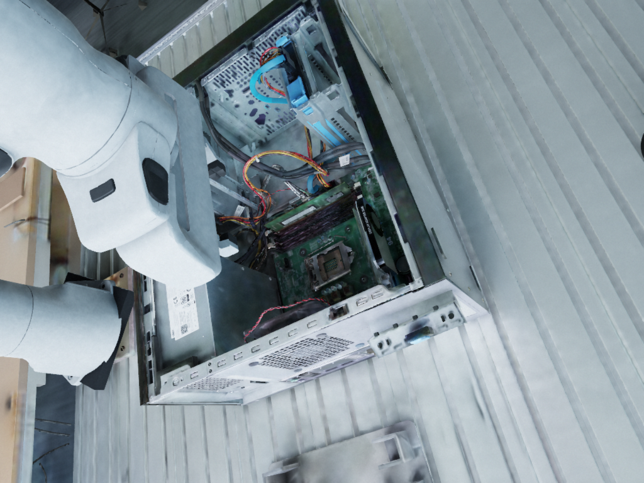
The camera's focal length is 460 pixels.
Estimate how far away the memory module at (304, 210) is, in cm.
66.0
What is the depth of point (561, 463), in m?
0.439
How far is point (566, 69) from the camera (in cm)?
55.0
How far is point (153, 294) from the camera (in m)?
0.558
